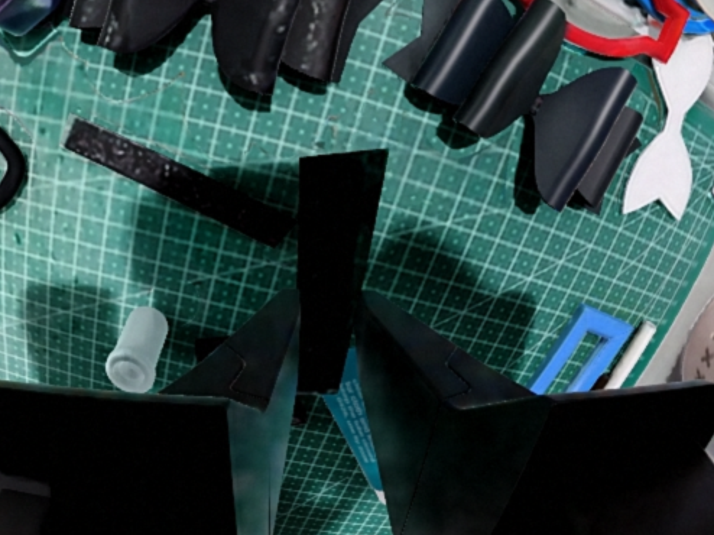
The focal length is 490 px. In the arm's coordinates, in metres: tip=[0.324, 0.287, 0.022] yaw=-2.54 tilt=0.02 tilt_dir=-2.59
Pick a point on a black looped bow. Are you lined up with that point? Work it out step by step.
Black looped bow: pixel (480, 71)
Going straight down, the gripper lands at: (312, 232)
Error right in the picture ~ 0.046 m
Error up in the picture ~ 0.057 m
Picture right, in the arm's axes = (cos(yaw), sin(yaw)) = (cos(-2.54), sin(-2.54)) = (-0.824, -0.566)
Picture up, in the arm's axes = (-sin(yaw), cos(yaw)) = (0.566, -0.824)
Move = error right * picture right + error up * picture up = 0.046 * (-0.824, -0.566) + 0.057 * (0.566, -0.824) = (-0.006, -0.073) m
Target = tip + move = (0.324, 0.287) + (-0.006, -0.073) = (0.318, 0.214) m
Distance to move = sqrt((-0.006)**2 + (-0.073)**2) = 0.073 m
Lined up (within 0.02 m)? 0.073 >= 0.02, so no
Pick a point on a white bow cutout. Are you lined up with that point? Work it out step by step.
White bow cutout: pixel (687, 68)
Going straight down, the gripper lands at: (312, 232)
Error right in the picture ~ 0.139 m
Error up in the picture ~ 0.075 m
Picture right, in the arm's axes = (cos(yaw), sin(yaw)) = (cos(-2.54), sin(-2.54)) = (-0.824, -0.566)
Picture up, in the arm's axes = (-sin(yaw), cos(yaw)) = (0.566, -0.824)
Move = error right * picture right + error up * picture up = 0.139 * (-0.824, -0.566) + 0.075 * (0.566, -0.824) = (-0.072, -0.140) m
Target = tip + move = (0.324, 0.287) + (-0.072, -0.140) = (0.252, 0.147) m
Distance to move = sqrt((-0.072)**2 + (-0.140)**2) = 0.157 m
Lined up (within 0.02 m)? 0.157 >= 0.02, so no
